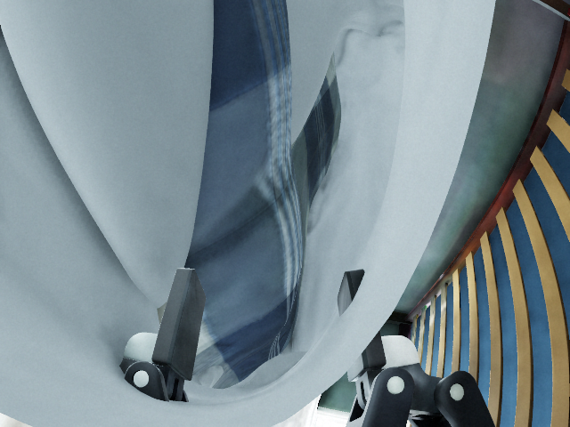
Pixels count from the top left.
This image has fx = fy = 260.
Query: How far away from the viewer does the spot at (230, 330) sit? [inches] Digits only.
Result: 6.9
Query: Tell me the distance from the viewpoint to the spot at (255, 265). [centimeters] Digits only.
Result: 16.5
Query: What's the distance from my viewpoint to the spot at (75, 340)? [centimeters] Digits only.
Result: 4.3
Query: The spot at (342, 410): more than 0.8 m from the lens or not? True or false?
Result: True
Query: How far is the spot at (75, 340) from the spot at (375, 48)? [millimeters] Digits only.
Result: 666
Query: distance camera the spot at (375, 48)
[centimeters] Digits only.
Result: 50.1
